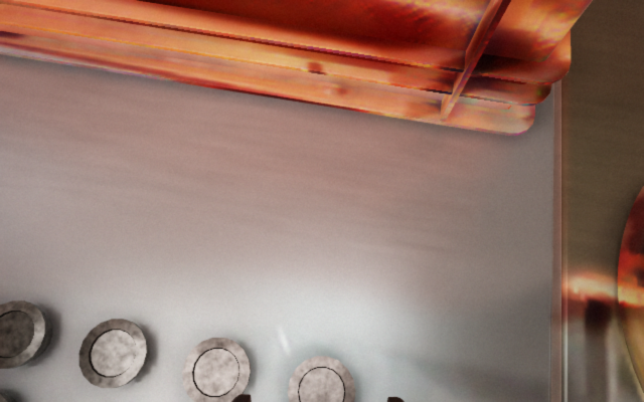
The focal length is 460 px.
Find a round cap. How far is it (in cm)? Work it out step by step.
Position in the image: (107, 363)
Edges: (78, 353), (149, 353)
Span in the image = 149 - 78 = 71 px
Physical span: about 2.5 cm
Depth = focal length * physical span / span in the image = 460 * 2.5 / 71 = 16.2 cm
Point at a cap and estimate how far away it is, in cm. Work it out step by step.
Position in the image: (222, 357)
Edges: (183, 369), (250, 369)
Span in the image = 250 - 183 = 67 px
Physical span: about 2.4 cm
Depth = focal length * physical span / span in the image = 460 * 2.4 / 67 = 16.5 cm
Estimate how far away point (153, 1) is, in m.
0.18
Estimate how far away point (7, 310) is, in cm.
16.9
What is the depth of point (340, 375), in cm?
16.3
